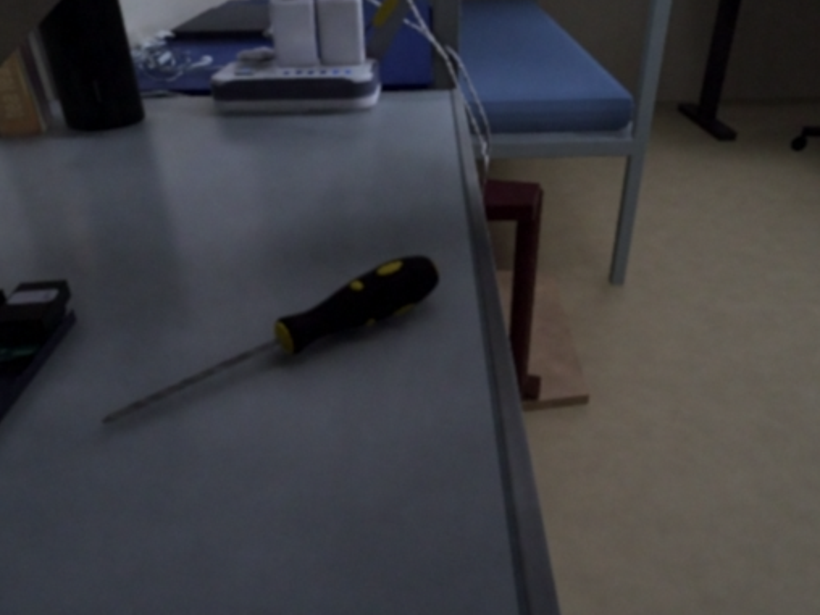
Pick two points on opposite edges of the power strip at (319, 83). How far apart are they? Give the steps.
Physical size ≈ 14.8 cm
Endpoints: (211, 87), (379, 82)
Size in the image = √((379 − 211)² + (87 − 82)²) = 168 px
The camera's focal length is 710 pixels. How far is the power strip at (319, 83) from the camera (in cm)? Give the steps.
Distance = focal length × physical size / size in the image = 710 × 14.8 / 168 = 62.5 cm
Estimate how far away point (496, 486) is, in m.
0.23
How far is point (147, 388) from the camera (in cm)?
28.2
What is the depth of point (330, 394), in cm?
27.5
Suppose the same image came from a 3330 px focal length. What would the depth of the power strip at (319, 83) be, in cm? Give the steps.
Distance = focal length × physical size / size in the image = 3330 × 14.8 / 168 = 293.4 cm
